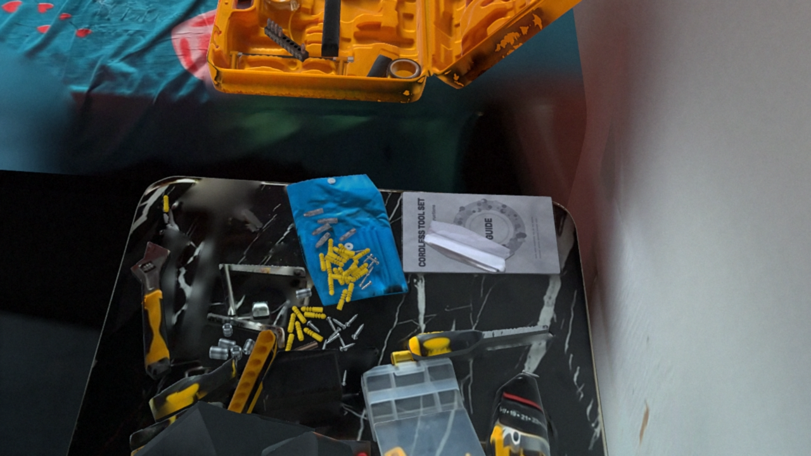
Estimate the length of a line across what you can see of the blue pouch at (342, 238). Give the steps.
Real size ≈ 10.7 cm
Opposite edges: (301, 249), (390, 227)
Size in the image = sqrt((390 - 301)^2 + (249 - 227)^2) = 92 px
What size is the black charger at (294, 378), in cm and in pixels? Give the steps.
Real size ≈ 7.8 cm
Opposite edges: (261, 382), (340, 373)
Size in the image = sqrt((340 - 261)^2 + (382 - 373)^2) = 80 px
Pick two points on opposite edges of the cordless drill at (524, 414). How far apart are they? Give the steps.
Real size ≈ 5.3 cm
Opposite edges: (491, 414), (544, 414)
Size in the image = 544 - 491 = 53 px
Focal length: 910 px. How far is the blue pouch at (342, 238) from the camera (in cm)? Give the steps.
Distance = focal length * real size / size in the image = 910 * 10.7 / 92 = 105.8 cm
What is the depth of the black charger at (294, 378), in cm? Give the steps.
Distance = focal length * real size / size in the image = 910 * 7.8 / 80 = 88.7 cm
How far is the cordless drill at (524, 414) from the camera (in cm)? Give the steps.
Distance = focal length * real size / size in the image = 910 * 5.3 / 53 = 91.0 cm
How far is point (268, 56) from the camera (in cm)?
123.4
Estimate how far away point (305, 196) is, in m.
1.080
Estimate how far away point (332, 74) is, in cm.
121.5
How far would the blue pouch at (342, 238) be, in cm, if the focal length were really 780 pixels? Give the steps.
Distance = focal length * real size / size in the image = 780 * 10.7 / 92 = 90.7 cm
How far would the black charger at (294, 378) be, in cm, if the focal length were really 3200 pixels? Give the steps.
Distance = focal length * real size / size in the image = 3200 * 7.8 / 80 = 312.0 cm
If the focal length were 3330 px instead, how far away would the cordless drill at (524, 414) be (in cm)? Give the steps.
Distance = focal length * real size / size in the image = 3330 * 5.3 / 53 = 333.0 cm
